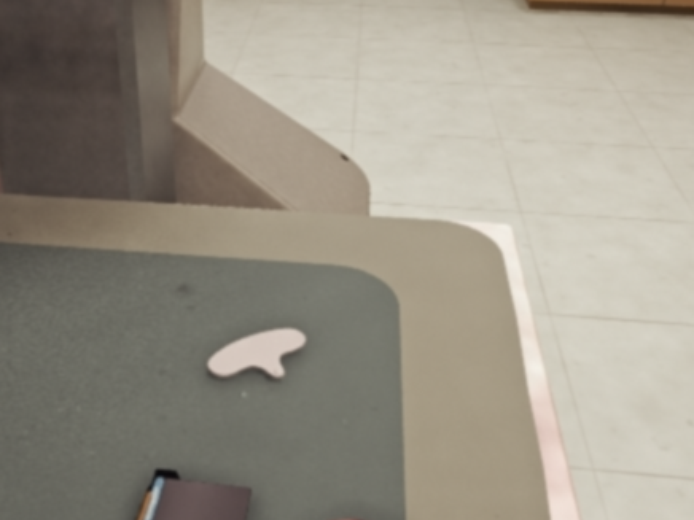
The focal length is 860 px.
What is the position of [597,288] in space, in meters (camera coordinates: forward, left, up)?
(1.460, -0.406, -0.045)

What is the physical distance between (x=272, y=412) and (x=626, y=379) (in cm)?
104.5

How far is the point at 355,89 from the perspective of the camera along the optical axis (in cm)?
213.1

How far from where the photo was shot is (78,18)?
57.0cm

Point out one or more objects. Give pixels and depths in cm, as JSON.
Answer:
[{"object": "dark display module", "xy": [210, 516], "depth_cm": 27.4}]

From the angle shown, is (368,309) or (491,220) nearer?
(368,309)

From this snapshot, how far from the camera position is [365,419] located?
0.323 metres

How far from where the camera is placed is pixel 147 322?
36.1cm

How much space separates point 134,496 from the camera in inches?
11.18

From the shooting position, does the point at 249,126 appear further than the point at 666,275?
No

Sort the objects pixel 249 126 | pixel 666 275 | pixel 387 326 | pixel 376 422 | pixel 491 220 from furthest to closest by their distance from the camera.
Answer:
pixel 491 220 → pixel 666 275 → pixel 249 126 → pixel 387 326 → pixel 376 422

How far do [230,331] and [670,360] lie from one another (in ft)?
3.585

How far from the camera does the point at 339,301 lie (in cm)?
38.3

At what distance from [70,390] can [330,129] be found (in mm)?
1642

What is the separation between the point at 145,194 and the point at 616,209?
4.026ft

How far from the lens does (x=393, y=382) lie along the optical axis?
341mm

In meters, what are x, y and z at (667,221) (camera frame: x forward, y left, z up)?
(1.657, -0.589, 0.073)

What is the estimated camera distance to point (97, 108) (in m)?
0.608
